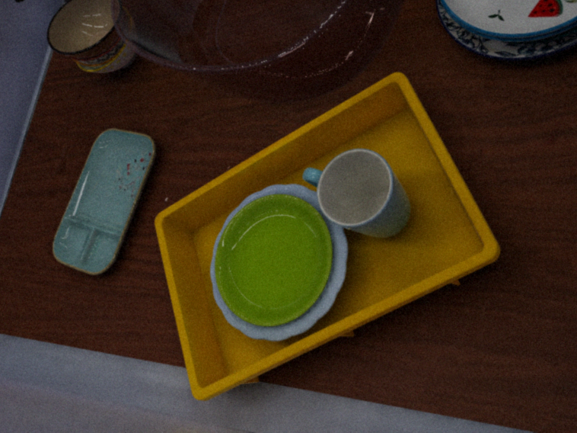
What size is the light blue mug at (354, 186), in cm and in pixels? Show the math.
Actual span ~ 10.4 cm
Edges: (337, 155), (383, 237)
Span in pixels = sqrt((383 - 337)**2 + (237 - 155)**2) = 94 px
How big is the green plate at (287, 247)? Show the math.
Actual span ~ 15.5 cm
Edges: (273, 194), (273, 326)
Span in pixels = 326 - 194 = 132 px
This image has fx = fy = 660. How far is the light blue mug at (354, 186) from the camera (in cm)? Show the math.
Distance = focal length * actual span / span in pixels = 660 * 10.4 / 94 = 73.0 cm
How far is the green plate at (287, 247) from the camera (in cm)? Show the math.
Distance = focal length * actual span / span in pixels = 660 * 15.5 / 132 = 77.5 cm
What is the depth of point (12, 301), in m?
1.04
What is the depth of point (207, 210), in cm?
87.1
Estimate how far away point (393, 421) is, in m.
0.69
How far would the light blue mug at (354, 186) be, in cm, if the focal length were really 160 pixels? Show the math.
Distance = focal length * actual span / span in pixels = 160 * 10.4 / 94 = 17.7 cm
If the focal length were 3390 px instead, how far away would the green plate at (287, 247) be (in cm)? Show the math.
Distance = focal length * actual span / span in pixels = 3390 * 15.5 / 132 = 398.1 cm
